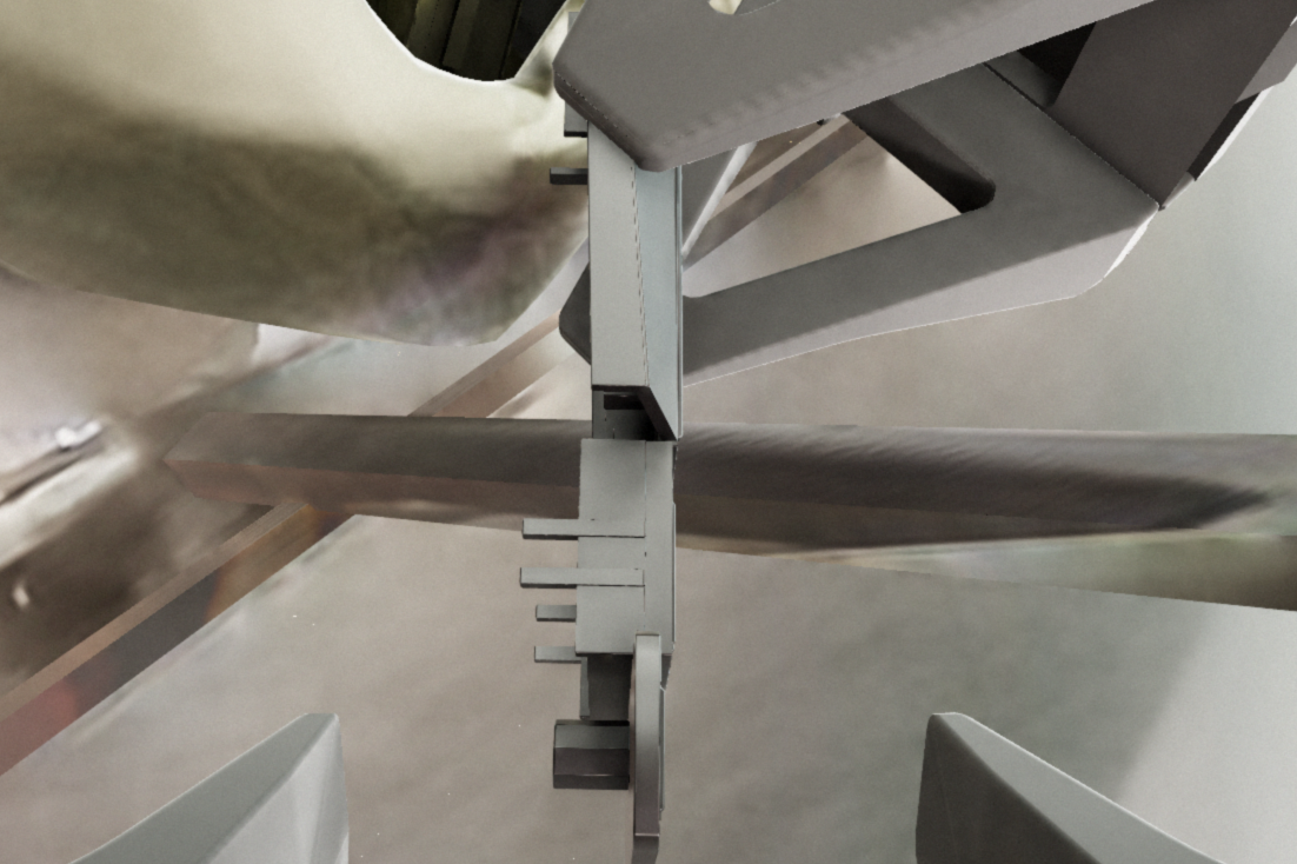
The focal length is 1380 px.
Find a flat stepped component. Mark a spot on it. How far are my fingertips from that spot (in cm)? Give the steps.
Where the fingertips would meet: at (632, 777), depth ≈ 11.6 cm
Flat stepped component: at (609, 646), depth ≈ 11.9 cm
Forward = object depth − fingertip depth = 11.9 − 11.6 = 0.3 cm
Right of the fingertips ≈ -0.2 cm
Down from the fingertips ≈ -1.0 cm
Straight-line distance = √(forward² + right² + down²) = √(0.3² + (-0.2)² + (-1.0)²) = 1.1 cm
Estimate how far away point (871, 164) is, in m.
1.427
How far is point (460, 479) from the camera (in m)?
0.618
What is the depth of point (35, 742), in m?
0.619
